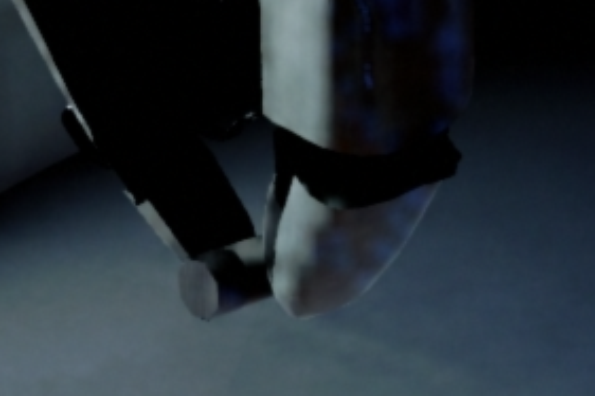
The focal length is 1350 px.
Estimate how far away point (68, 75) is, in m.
0.32
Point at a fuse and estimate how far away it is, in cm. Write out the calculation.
Pixel: (225, 280)
Edges: (215, 248), (235, 310)
Span in pixels = sqrt((235 - 215)^2 + (310 - 248)^2) = 65 px
Real span: about 1.5 cm
Distance = focal length * real span / span in pixels = 1350 * 1.5 / 65 = 31.2 cm
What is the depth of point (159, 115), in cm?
31.2
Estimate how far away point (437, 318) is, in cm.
52.5
